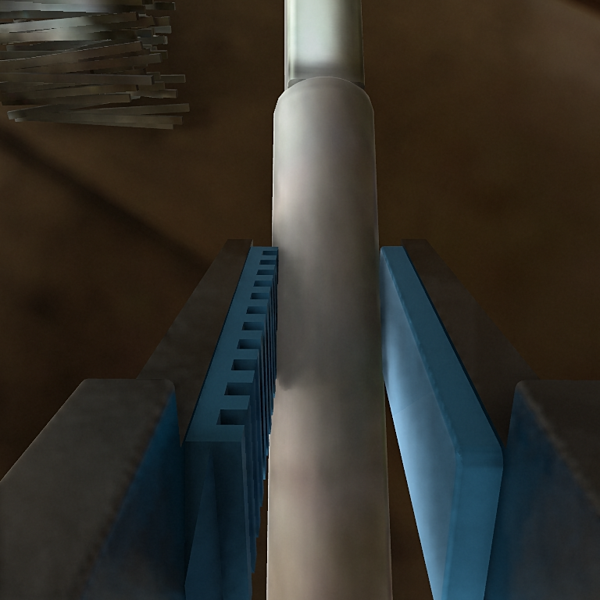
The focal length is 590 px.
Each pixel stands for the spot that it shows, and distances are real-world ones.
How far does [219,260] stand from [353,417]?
0.026 m

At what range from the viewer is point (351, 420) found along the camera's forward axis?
0.074 meters

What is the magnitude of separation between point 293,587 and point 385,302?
1.44 inches

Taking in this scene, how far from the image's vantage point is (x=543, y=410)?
0.033 metres

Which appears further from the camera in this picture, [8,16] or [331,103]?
[8,16]

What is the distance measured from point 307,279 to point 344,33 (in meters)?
0.042

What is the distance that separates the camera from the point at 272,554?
74 millimetres

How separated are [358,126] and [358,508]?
53 mm

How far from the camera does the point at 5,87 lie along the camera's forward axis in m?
0.122

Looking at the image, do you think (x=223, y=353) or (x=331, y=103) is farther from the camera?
(x=331, y=103)

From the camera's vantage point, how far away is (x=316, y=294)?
3.08 inches

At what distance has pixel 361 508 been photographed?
2.82 inches

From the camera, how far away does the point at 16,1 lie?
0.121 meters

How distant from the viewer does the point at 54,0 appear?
0.120 m

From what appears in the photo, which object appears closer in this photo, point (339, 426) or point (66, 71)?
point (339, 426)

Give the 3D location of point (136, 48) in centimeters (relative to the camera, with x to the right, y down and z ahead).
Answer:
(-3.2, -4.9, 11.5)

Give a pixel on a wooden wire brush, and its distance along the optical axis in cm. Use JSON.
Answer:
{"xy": [66, 77], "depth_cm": 11.6}

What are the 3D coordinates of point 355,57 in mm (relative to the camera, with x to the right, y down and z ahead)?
(9, -38, 92)
